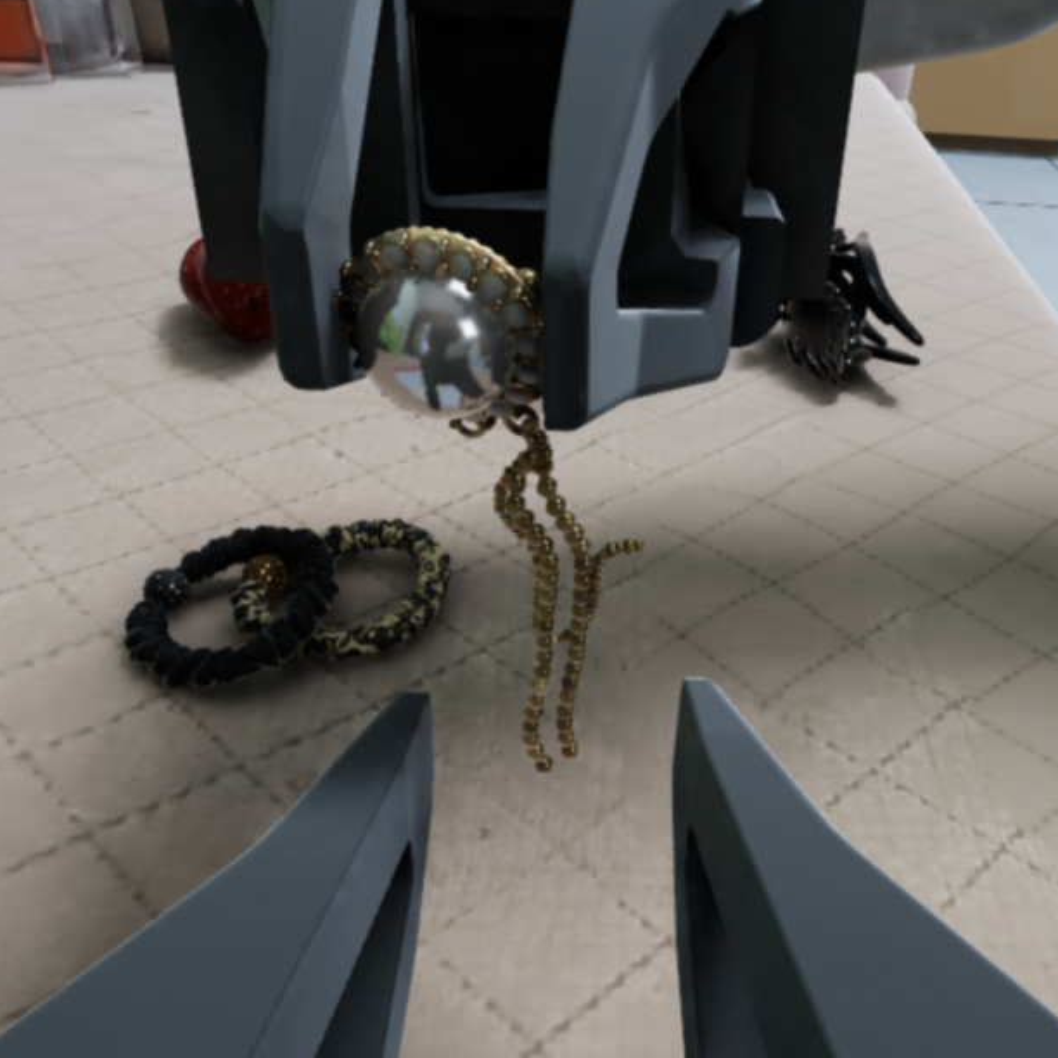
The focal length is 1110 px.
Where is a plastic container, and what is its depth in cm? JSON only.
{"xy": [9, 35], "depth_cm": 77.7}
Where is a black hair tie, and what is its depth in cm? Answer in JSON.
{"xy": [274, 541], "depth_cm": 32.0}
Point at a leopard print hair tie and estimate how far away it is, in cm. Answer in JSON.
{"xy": [422, 612], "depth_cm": 31.3}
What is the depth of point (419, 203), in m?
0.155
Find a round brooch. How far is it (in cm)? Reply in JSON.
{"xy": [446, 317], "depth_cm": 8.6}
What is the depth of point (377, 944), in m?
0.100
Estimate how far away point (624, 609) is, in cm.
32.7
